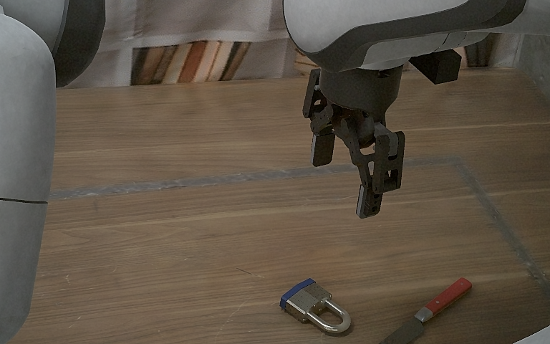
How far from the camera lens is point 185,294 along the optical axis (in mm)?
1412

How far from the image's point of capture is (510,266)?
1527 mm

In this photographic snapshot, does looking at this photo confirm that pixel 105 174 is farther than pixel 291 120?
No

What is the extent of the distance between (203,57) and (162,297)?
0.53 meters

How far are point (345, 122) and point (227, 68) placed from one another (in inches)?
30.08

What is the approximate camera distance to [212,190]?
1596 millimetres

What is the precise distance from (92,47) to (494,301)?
823mm

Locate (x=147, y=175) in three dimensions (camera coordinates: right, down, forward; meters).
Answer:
(-0.176, 0.005, 1.607)

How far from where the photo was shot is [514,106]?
6.148ft

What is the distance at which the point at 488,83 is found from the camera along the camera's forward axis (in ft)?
6.32

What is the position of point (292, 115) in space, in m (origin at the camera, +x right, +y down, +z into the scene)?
(0.027, -0.087, 1.779)

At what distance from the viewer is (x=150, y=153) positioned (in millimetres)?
1653

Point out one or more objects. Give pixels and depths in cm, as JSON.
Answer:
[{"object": "knife", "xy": [427, 311], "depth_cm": 141.8}]

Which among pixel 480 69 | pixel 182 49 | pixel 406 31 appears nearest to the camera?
pixel 406 31

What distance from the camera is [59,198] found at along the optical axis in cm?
154.2

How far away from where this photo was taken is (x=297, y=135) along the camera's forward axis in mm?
1732

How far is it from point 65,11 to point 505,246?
934 millimetres

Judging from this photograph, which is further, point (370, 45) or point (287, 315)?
point (287, 315)
